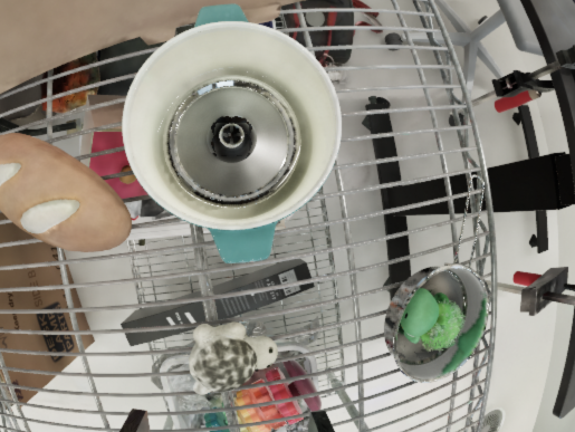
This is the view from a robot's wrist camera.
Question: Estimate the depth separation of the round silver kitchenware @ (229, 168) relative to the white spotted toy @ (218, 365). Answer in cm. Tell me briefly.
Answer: Looks like 2.9 cm.

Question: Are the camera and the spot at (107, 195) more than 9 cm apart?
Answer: yep

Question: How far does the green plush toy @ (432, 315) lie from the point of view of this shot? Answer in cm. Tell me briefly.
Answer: About 21.2 cm from the camera.

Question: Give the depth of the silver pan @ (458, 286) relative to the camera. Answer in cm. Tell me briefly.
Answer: About 25.6 cm.

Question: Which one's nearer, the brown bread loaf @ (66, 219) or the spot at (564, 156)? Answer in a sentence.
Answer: The brown bread loaf @ (66, 219) is nearer the lens.

